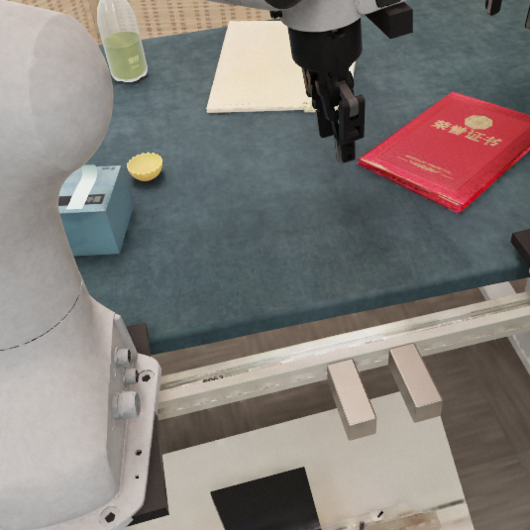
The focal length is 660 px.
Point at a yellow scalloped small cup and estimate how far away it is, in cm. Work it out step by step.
Location: (144, 172)
Edges: (126, 166), (162, 166)
Span in pixels = 162 - 126 = 36 px
Real span ≈ 5.1 cm
Depth = focal length × real span / span in pixels = 660 × 5.1 / 36 = 93.5 cm
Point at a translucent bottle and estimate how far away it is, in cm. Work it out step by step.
Location: (110, 12)
Edges: (103, 42), (139, 33)
Span in pixels = √((139 - 103)² + (42 - 33)²) = 37 px
Real span ≈ 5.9 cm
Depth = focal length × real span / span in pixels = 660 × 5.9 / 37 = 105.2 cm
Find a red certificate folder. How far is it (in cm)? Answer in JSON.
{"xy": [475, 131], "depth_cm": 91.9}
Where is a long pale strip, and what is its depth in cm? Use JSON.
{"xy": [79, 194], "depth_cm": 76.3}
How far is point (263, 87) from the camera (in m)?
1.033
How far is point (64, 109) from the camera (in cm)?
36.5
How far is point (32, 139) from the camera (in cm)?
36.1
